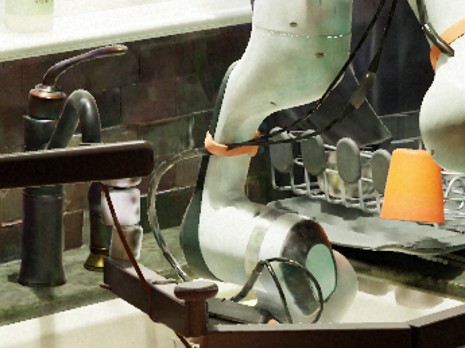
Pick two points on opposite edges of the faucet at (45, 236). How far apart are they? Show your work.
Real span ~ 4.9 cm
Opposite edges: (21, 237), (63, 236)
Apparent span = sqrt((63 - 21)**2 + (237 - 236)**2) = 42 px
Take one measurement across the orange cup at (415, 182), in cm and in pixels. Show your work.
Real span ~ 8.5 cm
Opposite edges: (412, 221), (418, 149)
Apparent span = sqrt((418 - 412)**2 + (221 - 149)**2) = 72 px
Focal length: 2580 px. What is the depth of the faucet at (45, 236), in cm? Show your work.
Depth = focal length * real span / apparent span = 2580 * 4.9 / 42 = 301.0 cm
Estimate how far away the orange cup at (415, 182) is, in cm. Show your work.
Depth = focal length * real span / apparent span = 2580 * 8.5 / 72 = 304.6 cm
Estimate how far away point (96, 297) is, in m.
3.042
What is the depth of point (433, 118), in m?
2.516
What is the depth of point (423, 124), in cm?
253.2
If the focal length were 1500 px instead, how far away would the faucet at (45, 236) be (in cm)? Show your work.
Depth = focal length * real span / apparent span = 1500 * 4.9 / 42 = 175.0 cm
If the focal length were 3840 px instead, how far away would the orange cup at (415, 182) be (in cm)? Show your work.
Depth = focal length * real span / apparent span = 3840 * 8.5 / 72 = 453.3 cm
